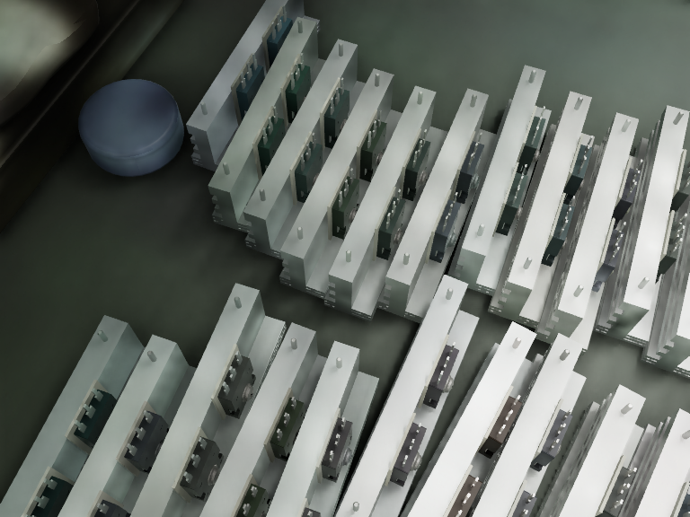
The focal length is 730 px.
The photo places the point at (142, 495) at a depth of 22.3 centimetres.
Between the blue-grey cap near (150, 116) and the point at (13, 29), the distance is 6.5 centimetres.
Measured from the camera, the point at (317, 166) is 29.1 centimetres away.
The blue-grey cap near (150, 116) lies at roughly 30.5 centimetres from the camera.
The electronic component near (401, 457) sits 22.9 centimetres from the camera.
